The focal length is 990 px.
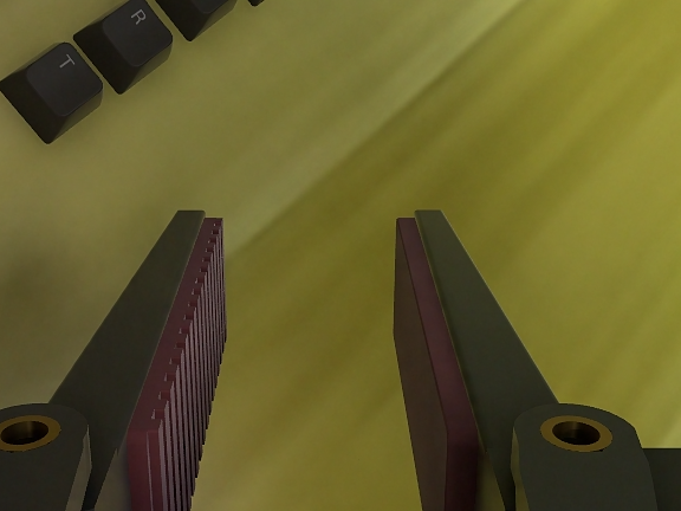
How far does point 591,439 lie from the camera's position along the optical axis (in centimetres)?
8.6

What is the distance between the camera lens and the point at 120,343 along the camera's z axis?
4.42 inches

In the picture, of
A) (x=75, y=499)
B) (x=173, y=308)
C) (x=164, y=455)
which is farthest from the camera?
(x=173, y=308)

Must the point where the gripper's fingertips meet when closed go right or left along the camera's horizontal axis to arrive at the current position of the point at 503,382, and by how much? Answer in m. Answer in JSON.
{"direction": "right", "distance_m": 0.022}

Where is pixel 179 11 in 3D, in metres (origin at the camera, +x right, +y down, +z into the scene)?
(-0.041, -0.061, 0.248)

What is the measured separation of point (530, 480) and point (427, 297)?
5.2cm

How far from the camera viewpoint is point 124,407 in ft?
0.322

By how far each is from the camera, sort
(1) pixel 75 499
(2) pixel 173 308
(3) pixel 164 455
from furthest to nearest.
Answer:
(2) pixel 173 308 → (3) pixel 164 455 → (1) pixel 75 499

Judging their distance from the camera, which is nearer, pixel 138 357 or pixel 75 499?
pixel 75 499

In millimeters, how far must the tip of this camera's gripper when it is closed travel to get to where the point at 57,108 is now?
93

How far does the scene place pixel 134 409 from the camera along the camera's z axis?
0.326 feet

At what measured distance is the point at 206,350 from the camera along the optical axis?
0.453ft

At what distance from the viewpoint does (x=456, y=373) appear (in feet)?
0.354

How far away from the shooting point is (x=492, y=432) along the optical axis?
0.309 ft

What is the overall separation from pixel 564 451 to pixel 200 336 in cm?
6.1

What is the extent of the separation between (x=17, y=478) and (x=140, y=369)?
30 mm

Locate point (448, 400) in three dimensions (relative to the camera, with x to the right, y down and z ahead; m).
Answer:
(0.011, 0.015, 0.102)

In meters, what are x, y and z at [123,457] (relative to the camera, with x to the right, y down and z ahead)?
(-0.021, 0.019, 0.094)

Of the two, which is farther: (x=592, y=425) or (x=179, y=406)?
(x=179, y=406)

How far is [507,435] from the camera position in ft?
0.308

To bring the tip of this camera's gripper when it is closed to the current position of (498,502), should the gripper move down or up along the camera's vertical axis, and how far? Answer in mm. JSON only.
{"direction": "down", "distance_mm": 17}

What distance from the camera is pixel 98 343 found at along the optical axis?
112 millimetres

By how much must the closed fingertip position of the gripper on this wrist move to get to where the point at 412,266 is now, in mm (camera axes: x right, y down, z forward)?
(15, -3, -23)

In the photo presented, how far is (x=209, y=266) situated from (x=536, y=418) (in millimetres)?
66

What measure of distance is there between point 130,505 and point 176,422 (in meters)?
0.014

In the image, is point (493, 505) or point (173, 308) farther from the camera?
point (173, 308)

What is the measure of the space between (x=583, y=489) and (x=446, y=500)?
0.94 inches
